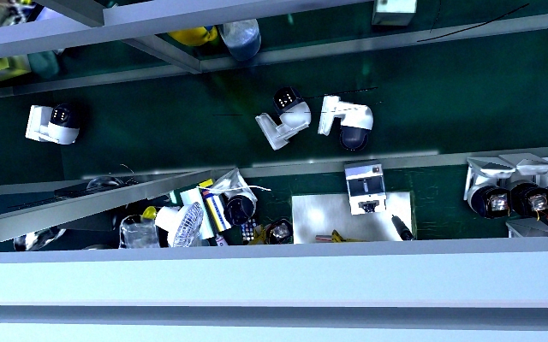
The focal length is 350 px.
**Question:** Between the spot at pixel (72, 15) and the spot at pixel (473, 224), which is further from where the shot was taken? Answer in a sentence.
**Answer:** Measured from the camera, the farther of the spot at pixel (473, 224) and the spot at pixel (72, 15) is the spot at pixel (473, 224).

**Question:** Determine whether the screw feeder at (364, 195) or the spot at pixel (318, 230) is closer to the camera. Answer in a sentence.
**Answer:** In the comparison between the screw feeder at (364, 195) and the spot at pixel (318, 230), the closer to the camera is the screw feeder at (364, 195).

**Question:** Tell me how far into the scene the spot at pixel (390, 141) sits, measured from the camera. Answer in a sentence.
**Answer:** The image puts the spot at pixel (390, 141) at a depth of 1.33 m.

